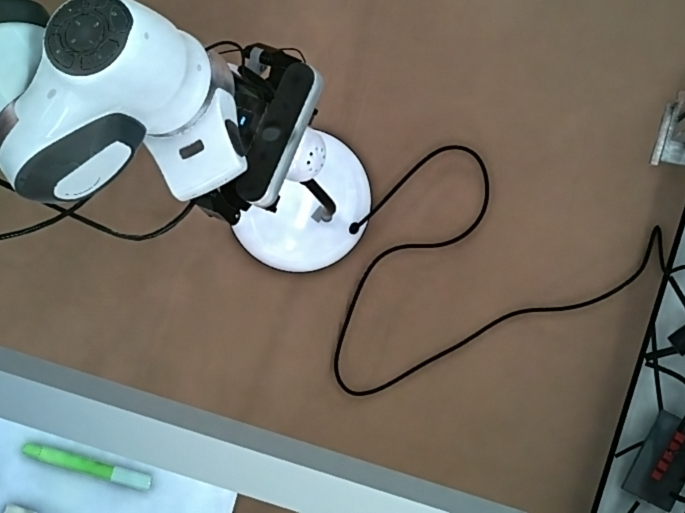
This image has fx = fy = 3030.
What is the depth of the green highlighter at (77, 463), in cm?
296.3
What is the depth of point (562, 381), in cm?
297.1
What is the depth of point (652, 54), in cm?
299.3
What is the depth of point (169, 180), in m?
2.439
